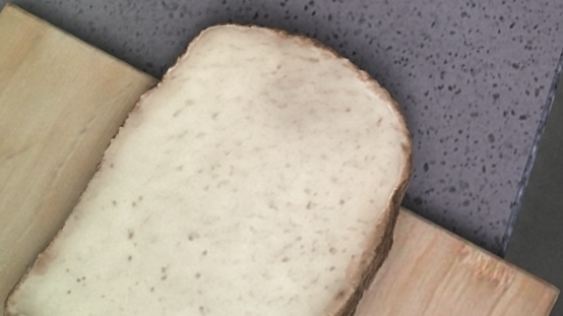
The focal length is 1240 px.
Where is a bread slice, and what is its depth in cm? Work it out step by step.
Position in the image: (299, 151)
Opposite edges: (108, 144), (356, 309)
Size in the image = √((356 - 108)² + (309 - 144)²) = 298 px
Actual size ≈ 10.6 cm
Distance from the camera = focal length · actual size / size in the image = 1240 · 10.6 / 298 = 44.1 cm
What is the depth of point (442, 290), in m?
0.45
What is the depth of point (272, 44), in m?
0.46
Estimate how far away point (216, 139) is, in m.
0.45
